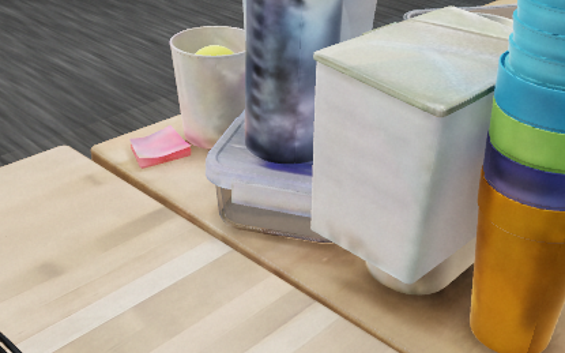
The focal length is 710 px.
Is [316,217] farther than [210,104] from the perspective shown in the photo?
No

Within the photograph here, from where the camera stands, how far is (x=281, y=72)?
63.4cm

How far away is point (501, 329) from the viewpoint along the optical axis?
1.789 feet

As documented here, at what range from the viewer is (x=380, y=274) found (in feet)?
2.051

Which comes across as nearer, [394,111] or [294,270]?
[394,111]

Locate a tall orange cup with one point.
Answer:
[518, 290]

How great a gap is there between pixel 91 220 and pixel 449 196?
0.366m

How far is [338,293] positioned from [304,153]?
5.44 inches

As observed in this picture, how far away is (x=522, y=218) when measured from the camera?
0.483 m

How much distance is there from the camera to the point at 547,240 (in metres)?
0.484

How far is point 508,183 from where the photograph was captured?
48.0 cm

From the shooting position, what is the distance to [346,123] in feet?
1.701

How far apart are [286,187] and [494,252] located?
20.7 centimetres

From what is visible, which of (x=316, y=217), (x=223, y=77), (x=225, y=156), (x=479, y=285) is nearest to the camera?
(x=479, y=285)

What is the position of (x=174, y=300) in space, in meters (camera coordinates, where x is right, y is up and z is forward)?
(-0.090, -0.104, 0.613)

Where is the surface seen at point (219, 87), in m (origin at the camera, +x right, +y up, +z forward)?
(-0.069, 0.099, 0.793)

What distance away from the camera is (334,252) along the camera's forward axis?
0.674 m
